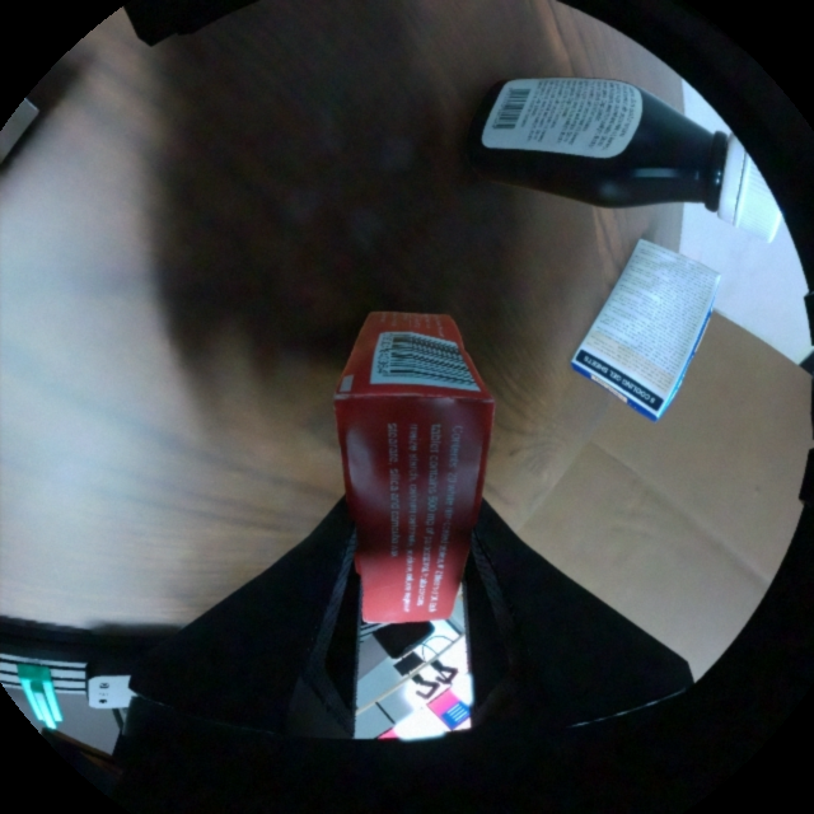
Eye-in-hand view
gripper advance to level with the black bottle at 612,169: 0.7 inches
finger alignment to the black bottle at 612,169: right by 2.3 inches, then up by 4.0 inches
